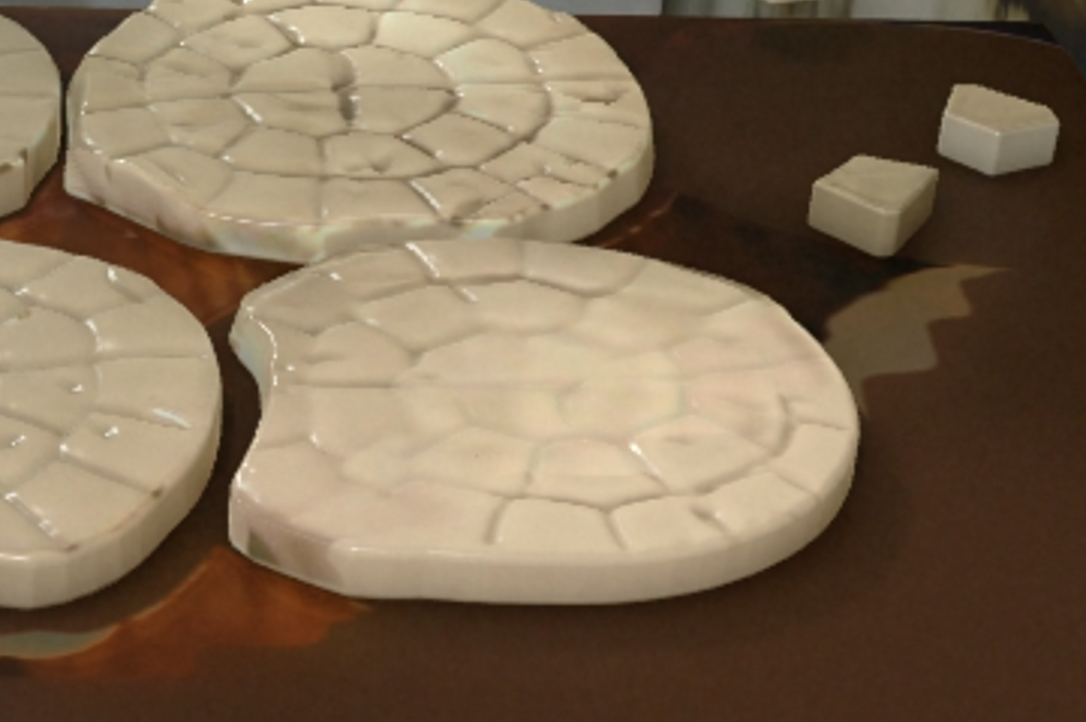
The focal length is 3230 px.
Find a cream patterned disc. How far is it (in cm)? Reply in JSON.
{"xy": [509, 103], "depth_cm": 149.6}
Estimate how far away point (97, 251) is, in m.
1.383
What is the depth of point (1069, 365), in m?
1.379
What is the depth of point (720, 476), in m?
1.229
